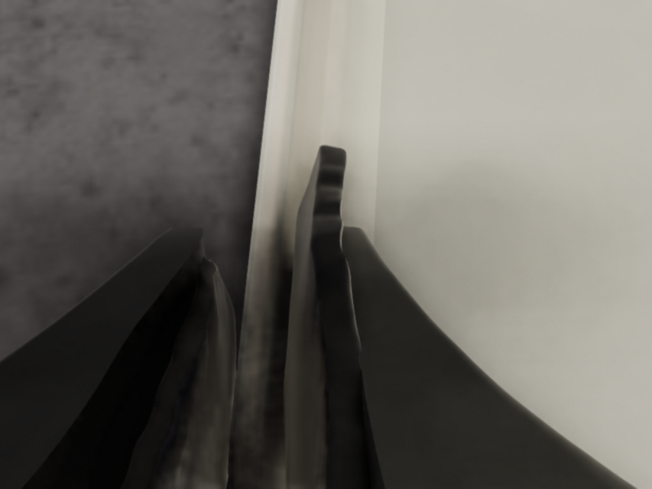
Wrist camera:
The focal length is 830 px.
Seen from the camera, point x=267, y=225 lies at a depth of 9.2 cm.
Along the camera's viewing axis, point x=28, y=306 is 10.4 cm out.
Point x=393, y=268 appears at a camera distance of 10.5 cm.
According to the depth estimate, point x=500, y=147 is 11.3 cm from the camera.
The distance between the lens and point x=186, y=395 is 6.1 cm.
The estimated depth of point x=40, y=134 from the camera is 11.3 cm.
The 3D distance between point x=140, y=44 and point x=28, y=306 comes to 4.1 cm.
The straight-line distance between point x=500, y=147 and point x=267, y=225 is 3.8 cm.
